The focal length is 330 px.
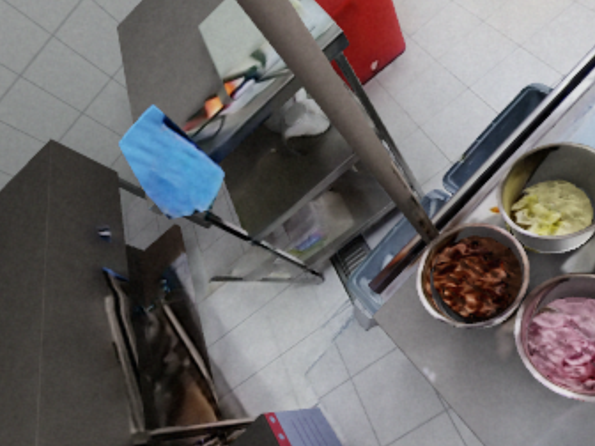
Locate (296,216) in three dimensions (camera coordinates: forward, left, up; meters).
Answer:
(1.731, -0.054, 0.006)

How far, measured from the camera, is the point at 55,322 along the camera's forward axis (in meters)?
1.243

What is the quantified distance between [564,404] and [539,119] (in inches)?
16.63

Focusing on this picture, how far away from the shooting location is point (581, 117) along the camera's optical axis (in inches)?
16.40

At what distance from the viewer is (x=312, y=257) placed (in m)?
1.556

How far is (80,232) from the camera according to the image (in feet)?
5.219

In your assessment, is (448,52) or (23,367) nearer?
(23,367)

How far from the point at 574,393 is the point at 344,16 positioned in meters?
1.919

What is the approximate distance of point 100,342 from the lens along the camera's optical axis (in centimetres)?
128.4

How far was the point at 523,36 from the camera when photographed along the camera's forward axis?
150.5cm

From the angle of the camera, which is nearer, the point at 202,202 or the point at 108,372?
the point at 202,202

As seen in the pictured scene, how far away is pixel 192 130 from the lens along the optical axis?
111.0cm

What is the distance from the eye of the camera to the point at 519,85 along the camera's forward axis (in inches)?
55.26

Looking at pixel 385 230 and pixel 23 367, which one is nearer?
pixel 23 367

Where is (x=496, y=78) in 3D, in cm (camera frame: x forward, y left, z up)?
(149.9, -99.9, 69.1)

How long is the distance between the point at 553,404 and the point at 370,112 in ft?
3.109

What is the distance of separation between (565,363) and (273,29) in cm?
39.9
